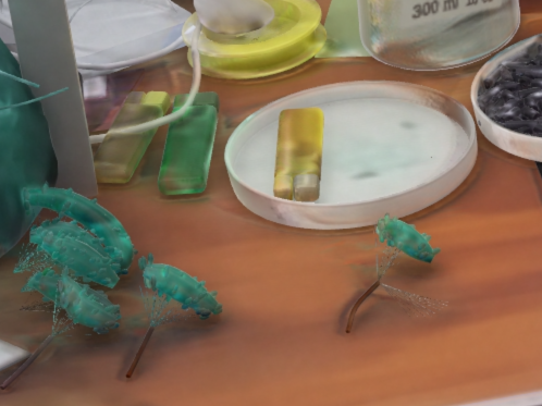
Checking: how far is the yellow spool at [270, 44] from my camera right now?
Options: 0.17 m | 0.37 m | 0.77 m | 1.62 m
1.62 m
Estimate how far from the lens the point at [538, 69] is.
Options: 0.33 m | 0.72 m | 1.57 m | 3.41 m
1.57 m
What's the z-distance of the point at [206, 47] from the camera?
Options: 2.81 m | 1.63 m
1.63 m
